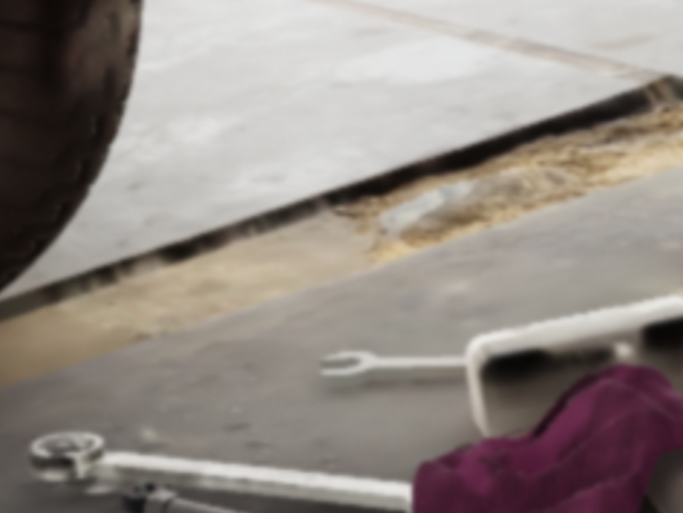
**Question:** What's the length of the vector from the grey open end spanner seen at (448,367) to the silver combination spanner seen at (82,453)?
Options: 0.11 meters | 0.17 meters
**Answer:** 0.17 meters

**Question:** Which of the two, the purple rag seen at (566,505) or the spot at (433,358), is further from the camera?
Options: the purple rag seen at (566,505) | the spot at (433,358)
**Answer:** the spot at (433,358)

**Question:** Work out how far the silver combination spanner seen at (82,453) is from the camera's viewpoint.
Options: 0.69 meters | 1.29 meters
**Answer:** 1.29 meters

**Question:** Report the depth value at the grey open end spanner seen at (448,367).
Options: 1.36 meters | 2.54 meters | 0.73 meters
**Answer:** 1.36 meters

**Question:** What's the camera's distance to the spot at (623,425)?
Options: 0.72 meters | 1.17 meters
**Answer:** 1.17 meters

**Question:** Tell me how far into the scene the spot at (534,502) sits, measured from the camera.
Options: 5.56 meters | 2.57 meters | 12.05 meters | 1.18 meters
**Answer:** 1.18 meters

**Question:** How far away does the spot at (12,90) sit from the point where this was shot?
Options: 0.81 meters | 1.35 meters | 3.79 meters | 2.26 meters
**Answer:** 1.35 meters

